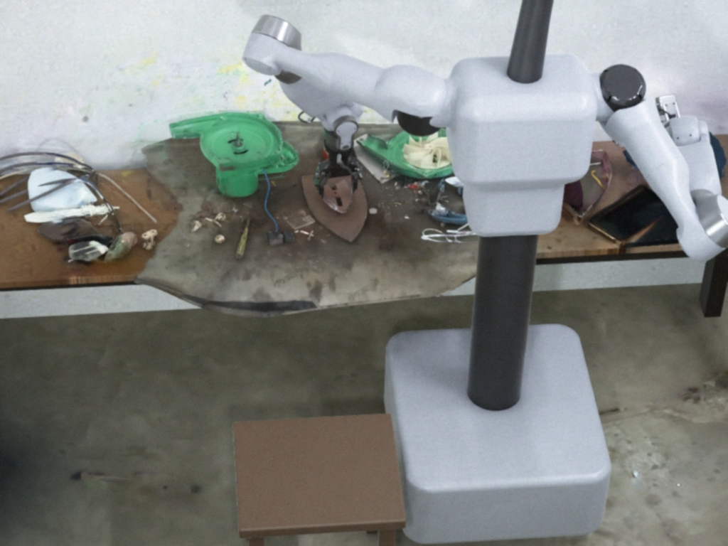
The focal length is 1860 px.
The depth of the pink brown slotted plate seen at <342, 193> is 4.43 m.
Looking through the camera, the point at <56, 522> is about 4.42 m away.
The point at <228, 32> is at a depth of 4.39 m.
